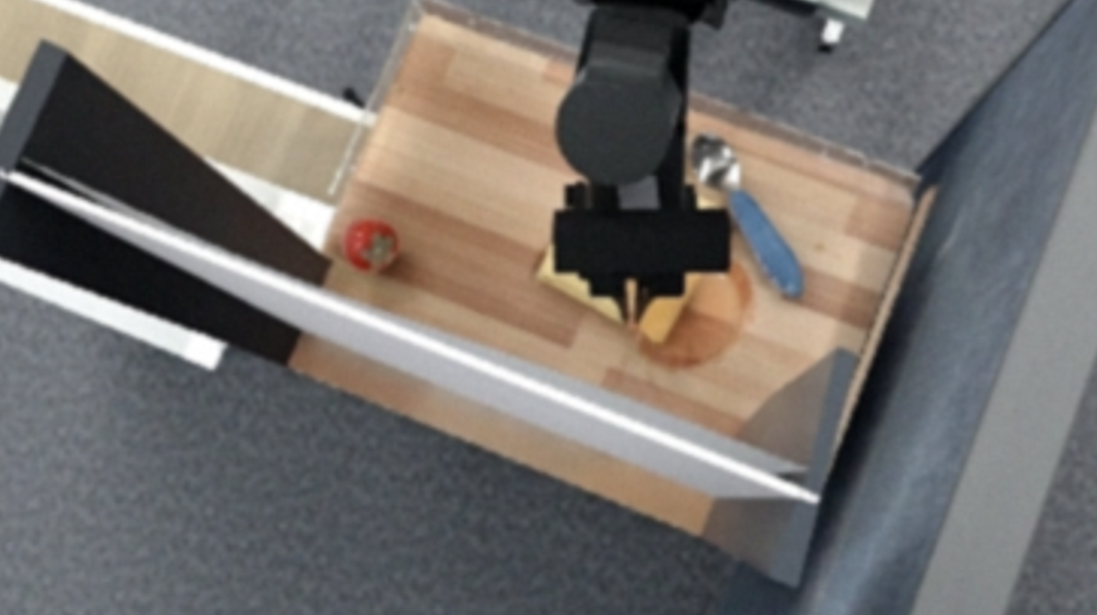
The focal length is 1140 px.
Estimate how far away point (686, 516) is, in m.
0.809
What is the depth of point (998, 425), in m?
0.573
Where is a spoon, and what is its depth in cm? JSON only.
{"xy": [713, 156], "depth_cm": 83.9}
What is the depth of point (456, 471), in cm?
142.7
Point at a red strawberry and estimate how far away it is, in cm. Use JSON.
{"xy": [365, 234], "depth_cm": 81.1}
